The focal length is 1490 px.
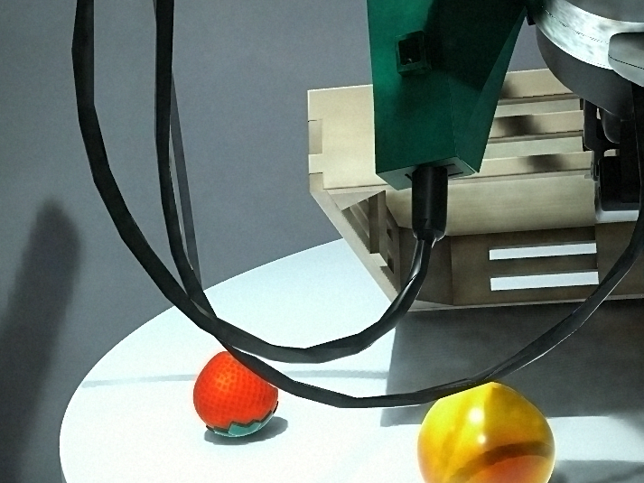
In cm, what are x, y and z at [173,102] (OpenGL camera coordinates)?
(-16.0, 15.0, -160.9)

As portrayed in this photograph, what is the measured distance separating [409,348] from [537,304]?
11.2 cm

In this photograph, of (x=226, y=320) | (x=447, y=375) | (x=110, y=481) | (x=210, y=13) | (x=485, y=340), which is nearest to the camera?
(x=110, y=481)

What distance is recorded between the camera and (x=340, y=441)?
0.761m

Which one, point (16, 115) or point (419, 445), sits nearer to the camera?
point (419, 445)

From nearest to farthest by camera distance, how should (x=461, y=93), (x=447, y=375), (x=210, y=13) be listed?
(x=461, y=93) < (x=447, y=375) < (x=210, y=13)

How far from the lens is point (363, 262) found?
863mm

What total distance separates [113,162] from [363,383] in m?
0.826

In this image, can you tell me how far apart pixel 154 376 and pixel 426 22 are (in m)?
0.410

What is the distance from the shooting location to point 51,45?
159.6cm

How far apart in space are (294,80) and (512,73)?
2.926 feet

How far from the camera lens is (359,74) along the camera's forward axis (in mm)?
1600

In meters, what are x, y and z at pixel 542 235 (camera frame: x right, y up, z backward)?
(0.144, 0.004, -0.978)

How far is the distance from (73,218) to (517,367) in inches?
44.33

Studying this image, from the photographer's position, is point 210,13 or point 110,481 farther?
point 210,13

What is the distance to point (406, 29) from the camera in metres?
0.568

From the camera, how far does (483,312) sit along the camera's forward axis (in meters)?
0.972

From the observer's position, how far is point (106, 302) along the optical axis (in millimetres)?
1655

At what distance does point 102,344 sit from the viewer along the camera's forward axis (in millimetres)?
1665

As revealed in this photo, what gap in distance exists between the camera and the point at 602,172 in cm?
62.4

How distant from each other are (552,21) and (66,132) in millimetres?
1134

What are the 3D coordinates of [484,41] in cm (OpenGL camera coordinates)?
(6.1, 7.5, -55.9)

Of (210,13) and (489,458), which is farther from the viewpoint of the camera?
(210,13)
